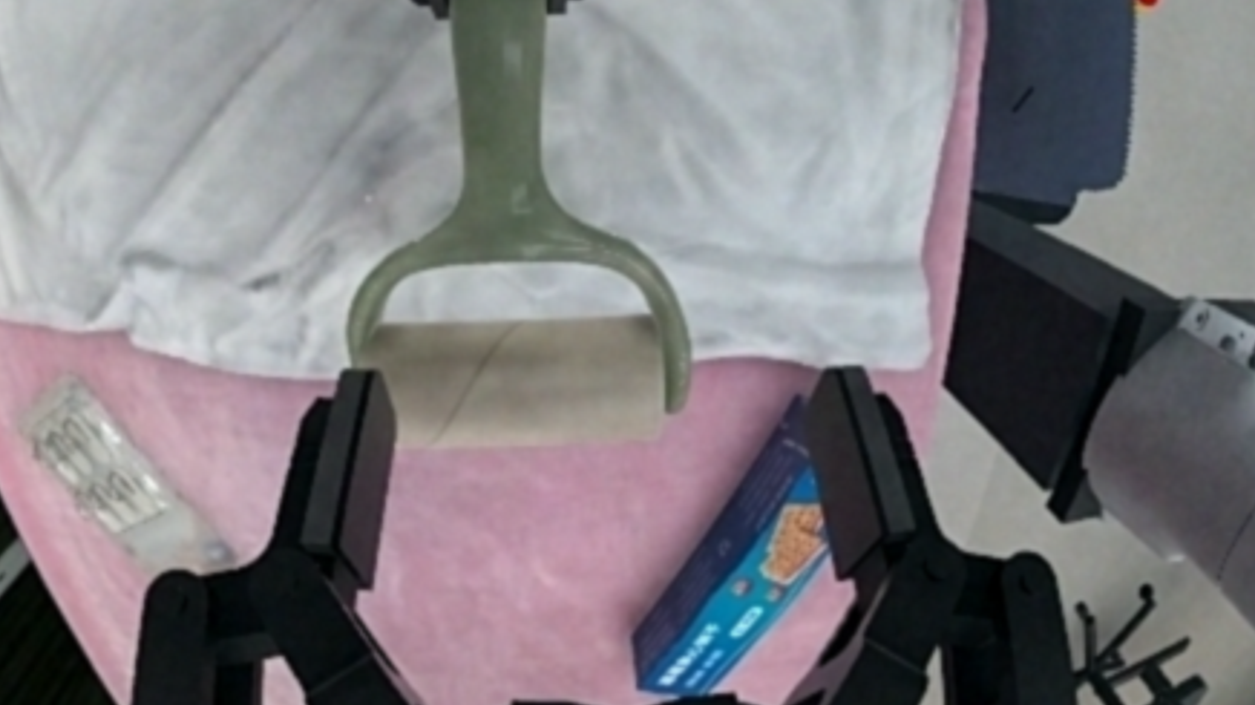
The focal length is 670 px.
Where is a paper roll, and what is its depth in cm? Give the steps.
Position in the image: (528, 404)
Edges: (509, 319), (513, 445)
Apparent size = √((513 − 509)² + (445 − 319)²) = 126 px
Actual size ≈ 4.2 cm
Depth = focal length × actual size ÷ apparent size = 670 × 4.2 ÷ 126 = 22.3 cm
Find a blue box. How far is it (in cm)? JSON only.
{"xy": [787, 528], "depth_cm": 31.7}
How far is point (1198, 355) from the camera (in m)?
0.286
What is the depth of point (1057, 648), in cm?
7.2
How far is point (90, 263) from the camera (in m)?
0.310
